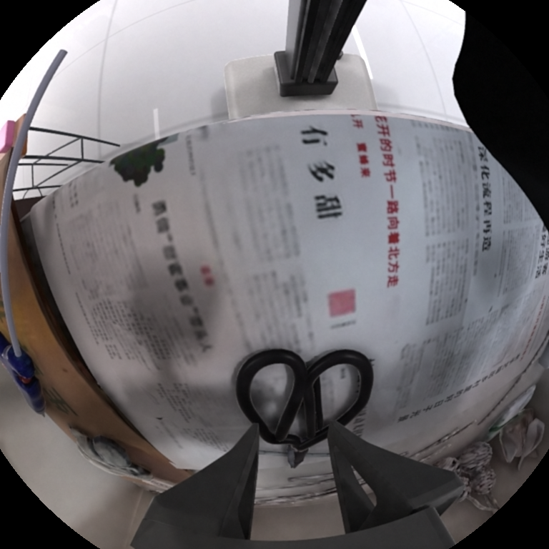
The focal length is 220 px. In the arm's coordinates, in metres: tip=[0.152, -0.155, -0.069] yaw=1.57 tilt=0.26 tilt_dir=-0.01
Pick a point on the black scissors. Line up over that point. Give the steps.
Black scissors: at (311, 395)
Where the gripper would land: (291, 396)
Gap right in the picture ~ 0.012 m
Gap up in the picture ~ 0.002 m
Picture right, in the arm's axes = (cos(yaw), sin(yaw)) = (cos(1.57), sin(1.57)) = (0.001, 1.000)
Picture up, in the arm's axes = (-sin(yaw), cos(yaw)) = (-1.000, 0.001)
Move = gap right * picture right + gap up * picture up = 0.012 * (0.001, 1.000) + 0.002 * (-1.000, 0.001) = (-0.002, 0.012) m
New position = tip + move = (0.152, -0.155) + (-0.002, 0.012) = (0.150, -0.143) m
Length of the move = sqrt((-0.002)**2 + 0.012**2) = 0.012 m
Lined up before moving (within 0.02 m)? 0.012 < 0.02, so yes
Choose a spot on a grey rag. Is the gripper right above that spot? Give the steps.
Grey rag: at (99, 446)
Where the gripper would land: (291, 396)
Gap right in the picture ~ -0.197 m
Gap up in the picture ~ -0.107 m
Picture right, in the arm's axes = (cos(yaw), sin(yaw)) = (cos(1.57), sin(1.57)) = (0.001, 1.000)
Picture up, in the arm's axes = (-sin(yaw), cos(yaw)) = (-1.000, 0.001)
Move = gap right * picture right + gap up * picture up = -0.197 * (0.001, 1.000) + (-0.107) * (-1.000, 0.001) = (0.107, -0.197) m
New position = tip + move = (0.152, -0.155) + (0.107, -0.197) = (0.259, -0.352) m
Length of the move = sqrt(0.107**2 + (-0.197)**2) = 0.224 m
Lined up (within 0.02 m)? 0.224 >= 0.02, so no
